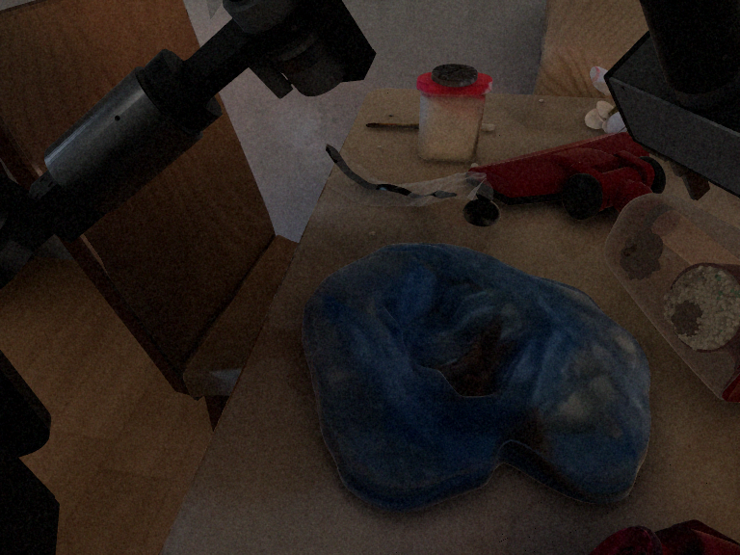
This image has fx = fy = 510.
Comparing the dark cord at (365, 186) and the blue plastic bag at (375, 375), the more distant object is the dark cord.
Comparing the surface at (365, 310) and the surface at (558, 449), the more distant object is the surface at (365, 310).
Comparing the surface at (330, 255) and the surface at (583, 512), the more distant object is the surface at (330, 255).
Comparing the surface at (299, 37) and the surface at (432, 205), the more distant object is the surface at (432, 205).
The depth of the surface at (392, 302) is 48.4 cm.
